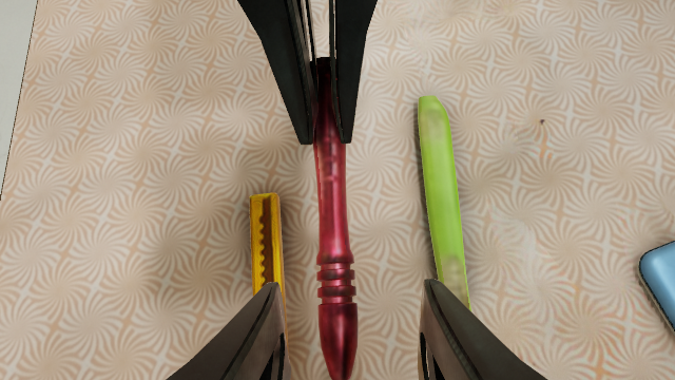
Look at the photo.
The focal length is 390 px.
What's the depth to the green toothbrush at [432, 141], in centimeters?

The green toothbrush at [432, 141] sits about 18.7 cm away.

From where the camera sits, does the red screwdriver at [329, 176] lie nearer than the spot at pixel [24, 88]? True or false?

true

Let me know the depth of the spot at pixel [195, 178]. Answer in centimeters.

The spot at pixel [195, 178] sits about 20.1 cm away.

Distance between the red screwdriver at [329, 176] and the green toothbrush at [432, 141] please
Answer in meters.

My estimate is 0.090 m.

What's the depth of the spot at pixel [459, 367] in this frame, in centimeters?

I'd estimate 6.1 cm.

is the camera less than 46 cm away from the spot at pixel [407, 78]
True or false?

true

